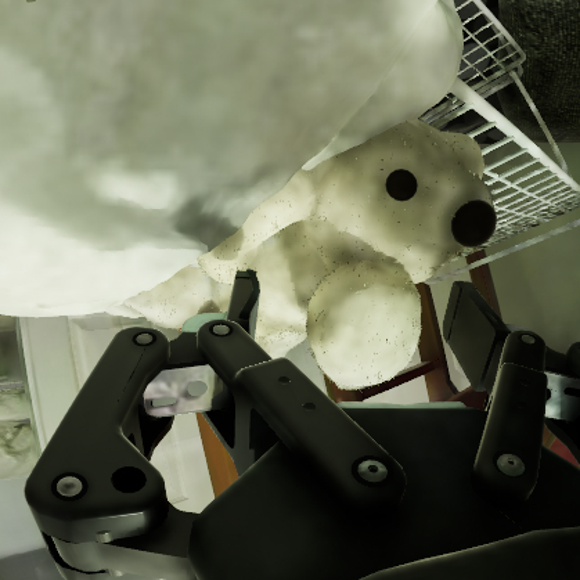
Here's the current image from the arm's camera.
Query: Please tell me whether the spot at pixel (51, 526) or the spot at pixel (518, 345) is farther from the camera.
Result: The spot at pixel (518, 345) is farther.
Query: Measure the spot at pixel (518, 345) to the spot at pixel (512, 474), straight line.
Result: Around 5.5 cm.
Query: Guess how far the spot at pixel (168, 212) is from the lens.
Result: About 13.2 cm from the camera.
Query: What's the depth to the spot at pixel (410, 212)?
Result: The spot at pixel (410, 212) sits about 14.1 cm away.
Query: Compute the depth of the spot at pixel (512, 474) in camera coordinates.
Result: The depth is 7.2 cm.
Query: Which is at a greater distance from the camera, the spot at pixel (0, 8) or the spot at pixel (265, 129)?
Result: The spot at pixel (265, 129) is further.
